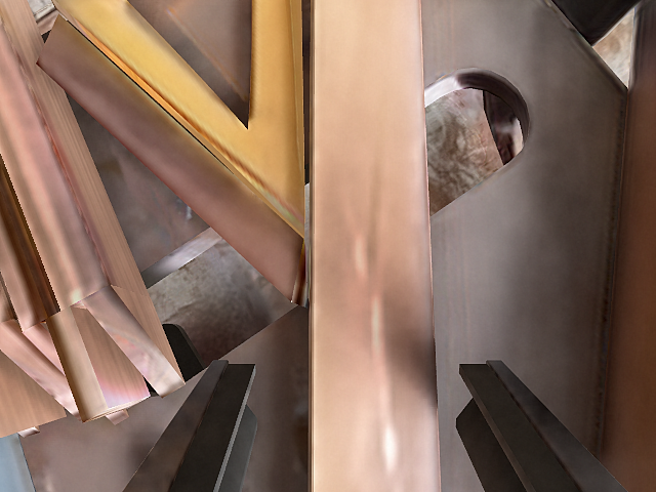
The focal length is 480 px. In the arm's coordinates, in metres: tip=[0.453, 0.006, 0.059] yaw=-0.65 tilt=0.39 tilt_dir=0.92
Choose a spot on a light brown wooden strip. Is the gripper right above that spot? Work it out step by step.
Light brown wooden strip: at (350, 122)
Where the gripper would land: (351, 377)
Error right in the image ~ -0.001 m
Error up in the image ~ 0.081 m
Image right, in the arm's axes = (cos(yaw), sin(yaw)) = (cos(-0.65), sin(-0.65)) = (0.796, -0.605)
Image up, in the arm's axes = (-sin(yaw), cos(yaw)) = (0.605, 0.796)
Move = error right * image right + error up * image up = -0.001 * (0.796, -0.605) + 0.081 * (0.605, 0.796) = (0.048, 0.065) m
Goal = tip + move = (0.453, 0.006) + (0.048, 0.065) = (0.501, 0.071) m
Length of the move = sqrt(0.048**2 + 0.065**2) = 0.081 m
Lined up (within 0.02 m)? 0.081 >= 0.02, so no
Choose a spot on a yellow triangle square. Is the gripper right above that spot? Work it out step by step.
Yellow triangle square: at (269, 240)
Where the gripper would land: (351, 377)
Error right in the image ~ -0.027 m
Error up in the image ~ 0.045 m
Image right, in the arm's axes = (cos(yaw), sin(yaw)) = (cos(-0.65), sin(-0.65)) = (0.796, -0.605)
Image up, in the arm's axes = (-sin(yaw), cos(yaw)) = (0.605, 0.796)
Move = error right * image right + error up * image up = -0.027 * (0.796, -0.605) + 0.045 * (0.605, 0.796) = (0.006, 0.052) m
Goal = tip + move = (0.453, 0.006) + (0.006, 0.052) = (0.459, 0.058) m
Length of the move = sqrt(0.006**2 + 0.052**2) = 0.052 m
Lined up (within 0.02 m)? 0.052 >= 0.02, so no
